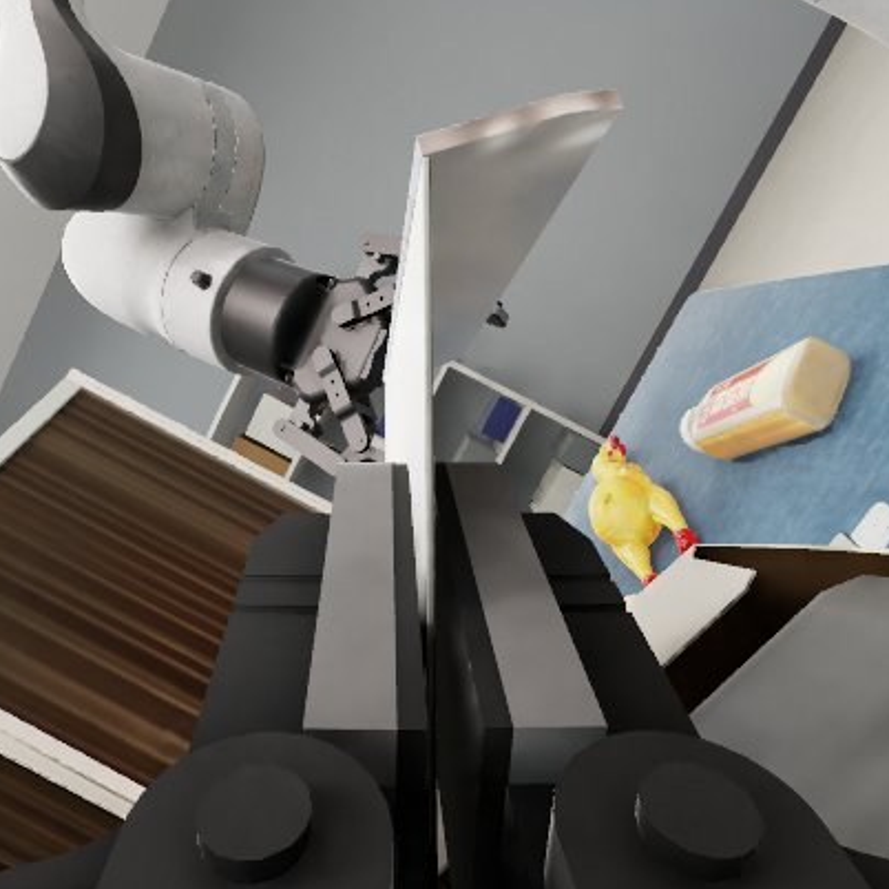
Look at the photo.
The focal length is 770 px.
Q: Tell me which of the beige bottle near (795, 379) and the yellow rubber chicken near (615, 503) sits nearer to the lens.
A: the beige bottle
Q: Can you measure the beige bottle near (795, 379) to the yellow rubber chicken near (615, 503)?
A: 21.9 centimeters
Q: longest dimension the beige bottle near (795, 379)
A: 13.3 centimeters
